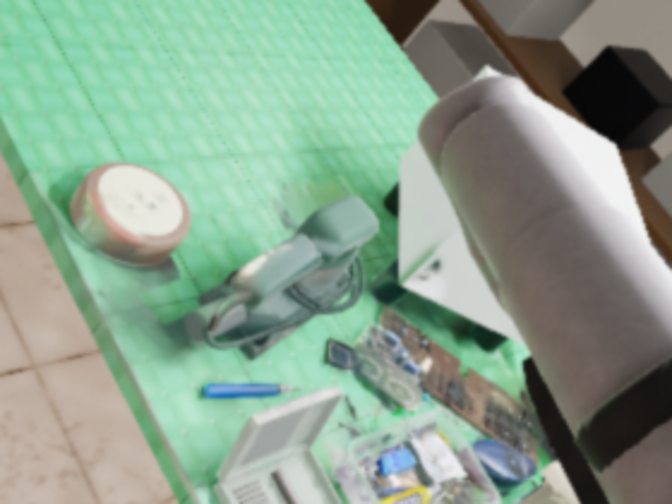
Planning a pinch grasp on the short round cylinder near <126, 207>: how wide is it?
4.7 inches
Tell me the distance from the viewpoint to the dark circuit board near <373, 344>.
44.1 inches
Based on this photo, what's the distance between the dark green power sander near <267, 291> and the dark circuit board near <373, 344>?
9.9 inches
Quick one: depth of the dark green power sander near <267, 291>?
35.7 inches
